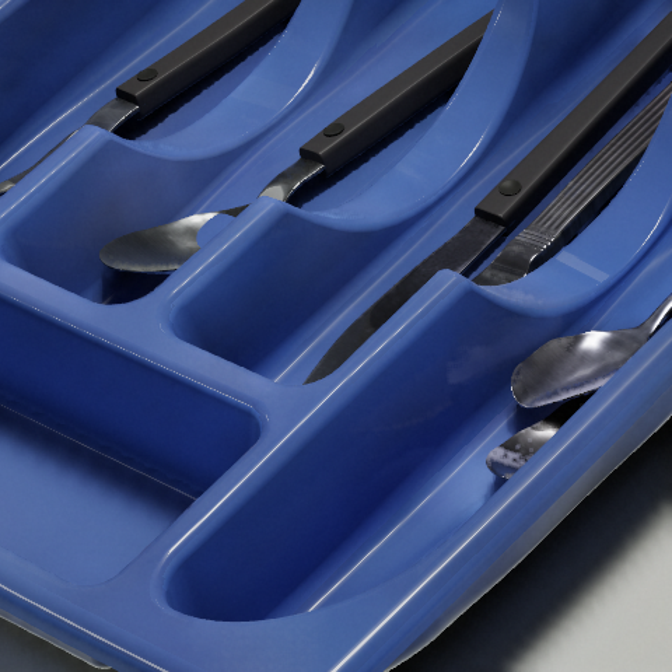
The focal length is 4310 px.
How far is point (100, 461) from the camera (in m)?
1.23
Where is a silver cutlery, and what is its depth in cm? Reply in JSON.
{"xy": [550, 382], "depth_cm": 120.7}
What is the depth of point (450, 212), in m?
1.28
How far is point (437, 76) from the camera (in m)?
1.31
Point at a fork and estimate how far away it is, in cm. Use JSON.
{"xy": [136, 94], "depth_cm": 132.7}
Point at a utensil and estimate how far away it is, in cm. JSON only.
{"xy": [394, 94], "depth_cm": 130.1}
